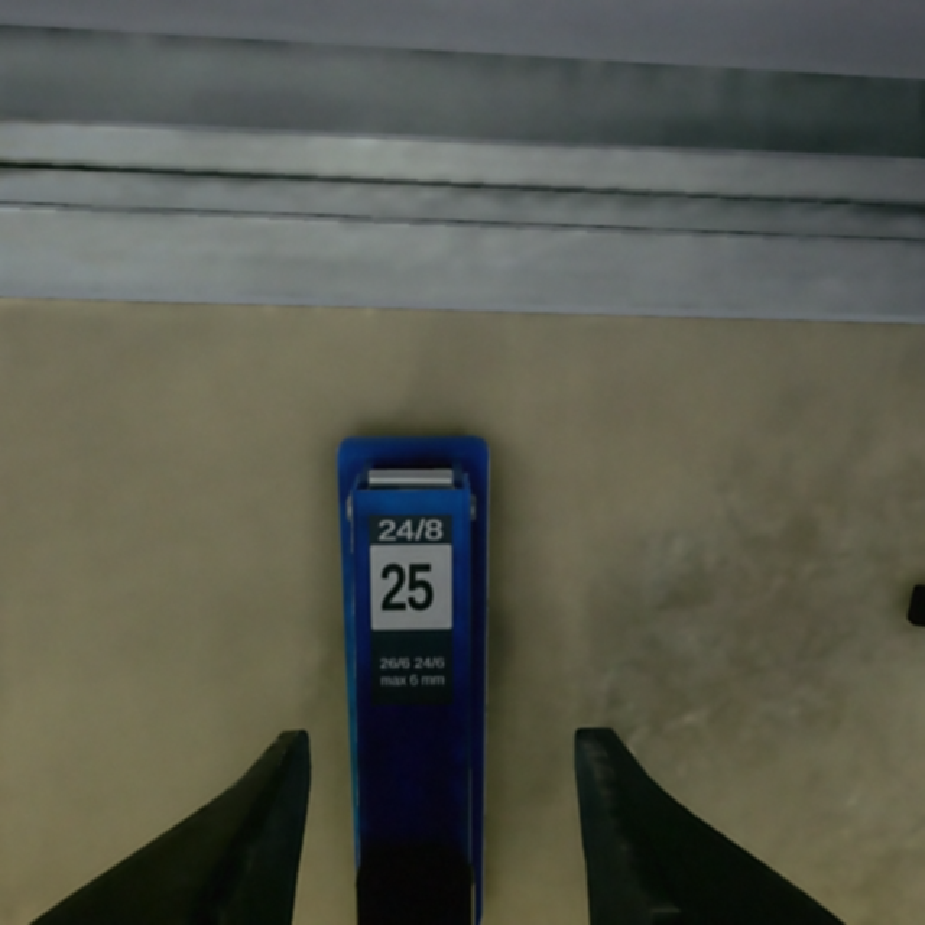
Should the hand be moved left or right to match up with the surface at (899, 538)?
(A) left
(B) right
(B) right
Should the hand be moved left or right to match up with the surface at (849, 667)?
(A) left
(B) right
(B) right
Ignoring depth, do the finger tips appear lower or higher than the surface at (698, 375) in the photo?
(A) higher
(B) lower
(B) lower
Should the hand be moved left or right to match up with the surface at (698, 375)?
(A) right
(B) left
(A) right
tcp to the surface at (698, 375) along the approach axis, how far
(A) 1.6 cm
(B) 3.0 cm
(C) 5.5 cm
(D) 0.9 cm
(B) 3.0 cm
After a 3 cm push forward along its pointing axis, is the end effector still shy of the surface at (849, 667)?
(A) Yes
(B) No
(A) Yes
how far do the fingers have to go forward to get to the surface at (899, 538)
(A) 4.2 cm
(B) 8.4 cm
(A) 4.2 cm
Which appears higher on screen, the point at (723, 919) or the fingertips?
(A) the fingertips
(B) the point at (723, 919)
(A) the fingertips
